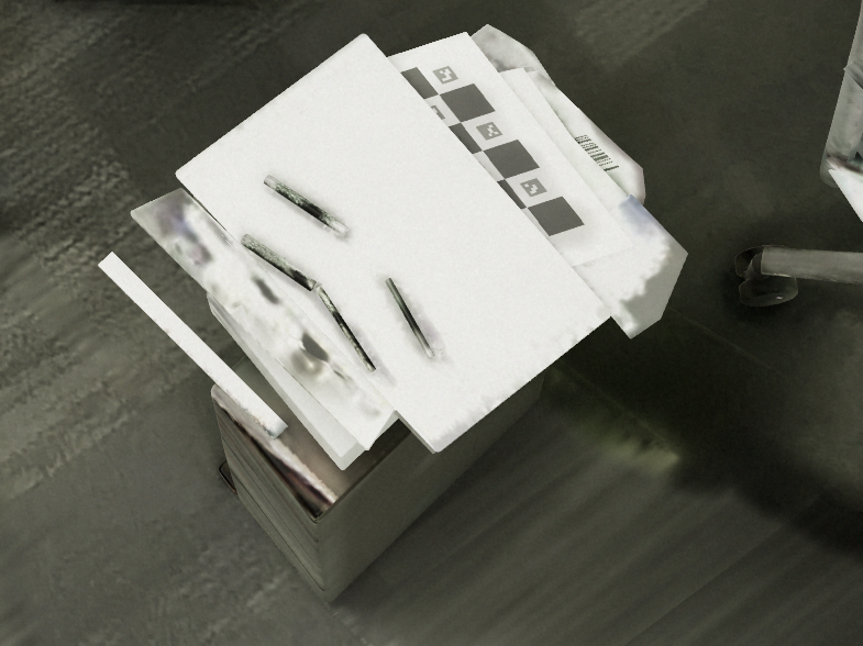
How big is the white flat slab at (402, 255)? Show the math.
Actual size ≈ 34.0 cm
Endpoints: (255, 365), (588, 118)
Size in pixels = sqrt((588 - 255)^2 + (365 - 118)^2) = 415 px
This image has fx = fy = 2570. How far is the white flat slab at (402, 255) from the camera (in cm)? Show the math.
Distance from the camera = focal length * actual size / size in pixels = 2570 * 34.0 / 415 = 210.6 cm
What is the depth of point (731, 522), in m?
2.651
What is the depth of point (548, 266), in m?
2.058
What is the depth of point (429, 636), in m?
2.632
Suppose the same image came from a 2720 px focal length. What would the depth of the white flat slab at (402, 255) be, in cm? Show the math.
Distance from the camera = focal length * actual size / size in pixels = 2720 * 34.0 / 415 = 222.8 cm
